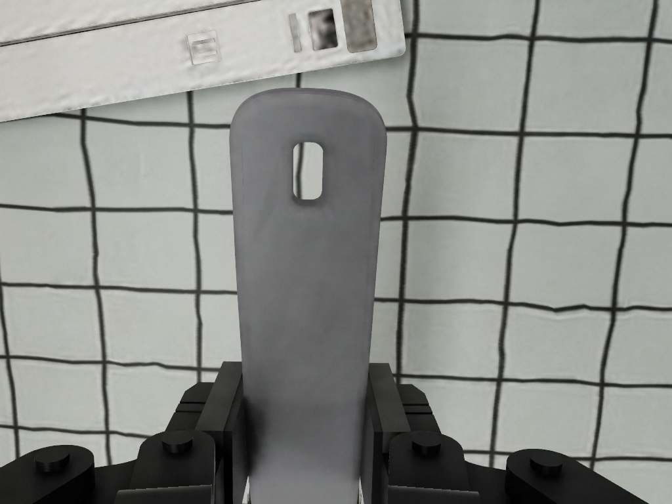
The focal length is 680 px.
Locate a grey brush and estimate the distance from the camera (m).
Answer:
(291, 391), 0.132 m

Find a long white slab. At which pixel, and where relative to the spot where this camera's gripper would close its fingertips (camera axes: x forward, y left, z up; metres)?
(23, 84), offset (0.123, 0.118, 0.103)

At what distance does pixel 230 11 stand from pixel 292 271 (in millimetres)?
174

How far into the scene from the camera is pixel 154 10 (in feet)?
0.859

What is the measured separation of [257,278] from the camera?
0.384ft

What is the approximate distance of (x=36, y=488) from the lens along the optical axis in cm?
9.7

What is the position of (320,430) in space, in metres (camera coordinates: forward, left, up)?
(0.137, 0.003, -0.036)

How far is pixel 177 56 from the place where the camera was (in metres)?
0.265

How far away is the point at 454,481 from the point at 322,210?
0.047 meters

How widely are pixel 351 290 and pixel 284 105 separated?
3.5cm

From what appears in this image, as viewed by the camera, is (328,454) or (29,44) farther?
(29,44)

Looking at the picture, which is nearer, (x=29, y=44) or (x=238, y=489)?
(x=238, y=489)

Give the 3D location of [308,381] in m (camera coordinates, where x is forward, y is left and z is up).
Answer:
(0.130, 0.005, -0.025)

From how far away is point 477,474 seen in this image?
114 mm

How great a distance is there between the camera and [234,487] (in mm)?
123

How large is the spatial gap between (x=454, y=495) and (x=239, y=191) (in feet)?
0.184

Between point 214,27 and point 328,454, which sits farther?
point 214,27

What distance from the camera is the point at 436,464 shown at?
0.107 m

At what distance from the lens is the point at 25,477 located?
0.329 feet
